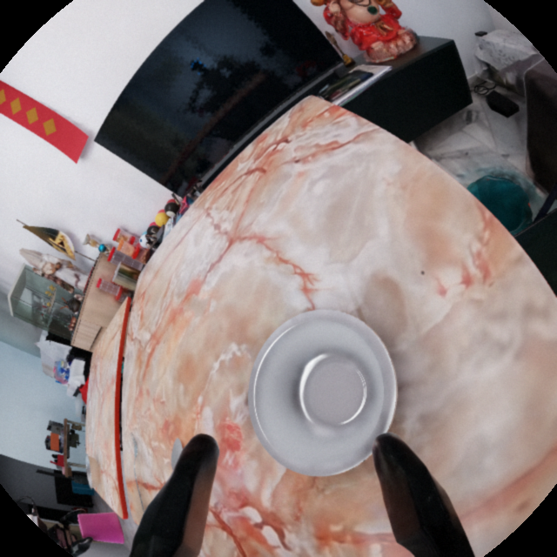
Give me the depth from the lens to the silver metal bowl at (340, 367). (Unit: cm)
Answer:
18.8 cm
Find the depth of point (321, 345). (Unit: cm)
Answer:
20.0 cm
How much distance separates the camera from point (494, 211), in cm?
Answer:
59.1 cm
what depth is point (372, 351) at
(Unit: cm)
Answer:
13.9 cm
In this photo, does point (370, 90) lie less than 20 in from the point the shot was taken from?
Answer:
no
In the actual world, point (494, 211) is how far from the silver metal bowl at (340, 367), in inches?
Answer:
35.4 in
